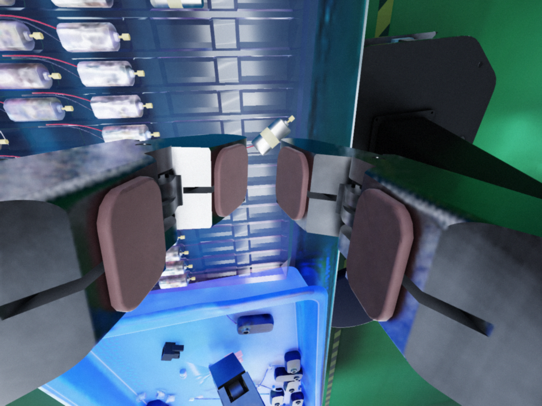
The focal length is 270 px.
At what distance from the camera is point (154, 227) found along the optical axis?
0.07 metres

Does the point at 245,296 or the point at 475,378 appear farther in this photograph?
the point at 245,296

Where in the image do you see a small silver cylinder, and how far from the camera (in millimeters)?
[267, 142], 162 millimeters

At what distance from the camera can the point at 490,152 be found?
119.6 centimetres

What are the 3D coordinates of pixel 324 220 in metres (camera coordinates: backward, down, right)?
(-0.110, 0.007, 0.022)

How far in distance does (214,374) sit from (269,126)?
0.29m

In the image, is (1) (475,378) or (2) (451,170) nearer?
(1) (475,378)

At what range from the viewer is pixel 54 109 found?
0.14 meters

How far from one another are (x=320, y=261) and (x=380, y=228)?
0.24m

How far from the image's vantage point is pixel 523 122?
3.695 ft

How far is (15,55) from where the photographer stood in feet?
0.42

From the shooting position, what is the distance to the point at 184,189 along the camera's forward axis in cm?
10.4

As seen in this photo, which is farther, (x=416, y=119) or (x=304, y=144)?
(x=416, y=119)

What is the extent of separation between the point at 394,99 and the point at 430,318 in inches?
31.53

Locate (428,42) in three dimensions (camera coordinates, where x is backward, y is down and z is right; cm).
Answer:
(-65.7, -38.9, 38.2)

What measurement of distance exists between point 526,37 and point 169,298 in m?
1.35

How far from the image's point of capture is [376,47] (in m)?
0.65

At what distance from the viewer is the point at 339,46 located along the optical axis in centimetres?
17.2

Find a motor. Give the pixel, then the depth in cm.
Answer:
(140, 129), 15.4 cm
